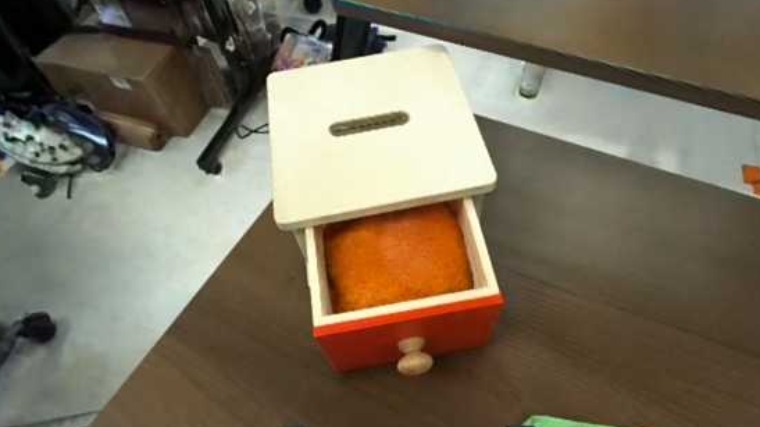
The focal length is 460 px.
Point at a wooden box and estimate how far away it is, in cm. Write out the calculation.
Position in the image: (423, 130)
Endpoints: (293, 232), (483, 198)
Apparent size = √((483 − 293)² + (232 − 198)²) = 193 px
Real size ≈ 13.4 cm
Distance = focal length × real size / apparent size = 460 × 13.4 / 193 = 31.9 cm
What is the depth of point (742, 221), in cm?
39.5
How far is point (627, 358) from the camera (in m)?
0.34
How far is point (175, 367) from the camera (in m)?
0.36
